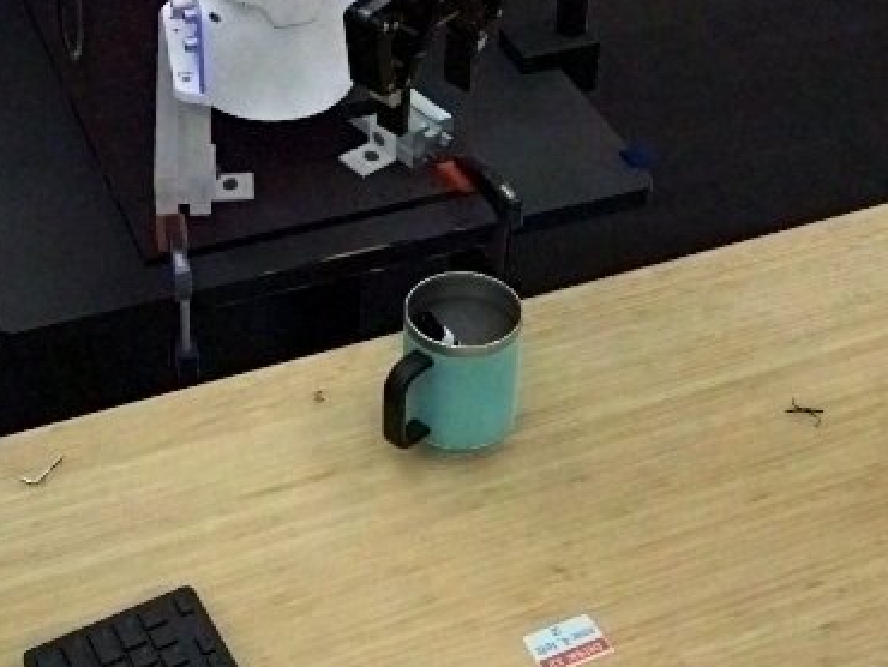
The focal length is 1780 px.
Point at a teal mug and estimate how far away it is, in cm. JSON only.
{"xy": [442, 387], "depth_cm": 133.3}
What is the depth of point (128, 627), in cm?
121.2
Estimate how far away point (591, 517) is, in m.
1.33
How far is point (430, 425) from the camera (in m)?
1.36
